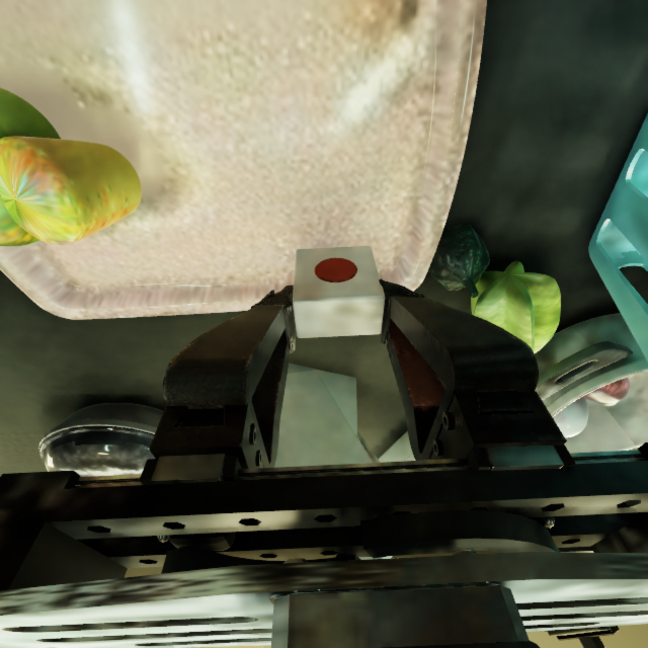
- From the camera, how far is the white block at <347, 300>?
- 12.1 centimeters.
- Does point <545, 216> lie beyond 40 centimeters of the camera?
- No.
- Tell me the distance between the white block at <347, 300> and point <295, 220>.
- 6.3 centimeters.
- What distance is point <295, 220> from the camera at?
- 16.2 centimeters.
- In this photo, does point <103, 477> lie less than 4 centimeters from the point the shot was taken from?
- No.
